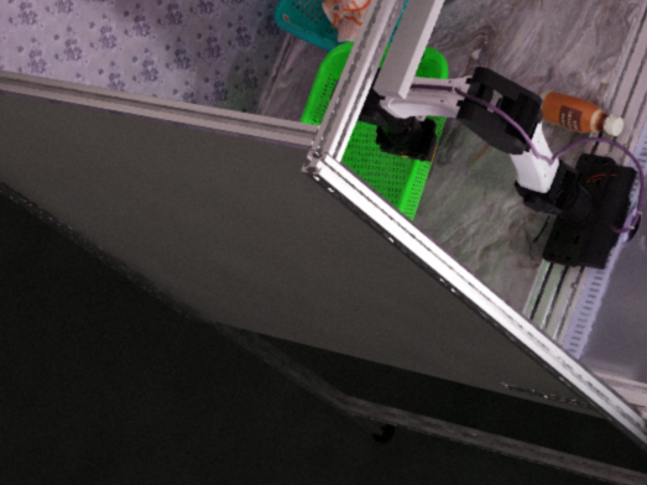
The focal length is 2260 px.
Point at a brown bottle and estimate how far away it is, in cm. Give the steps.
Location: (579, 114)
Opposite edges: (566, 128), (576, 96)
Span in the image = √((576 - 566)² + (128 - 96)²) = 34 px
Physical span ≈ 5.7 cm
Distance = focal length × physical span / span in the image = 2260 × 5.7 / 34 = 378.9 cm
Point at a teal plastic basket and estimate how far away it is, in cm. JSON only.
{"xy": [287, 19], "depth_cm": 424.5}
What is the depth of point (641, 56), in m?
3.921
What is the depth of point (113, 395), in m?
5.233
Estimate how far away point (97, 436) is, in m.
5.207
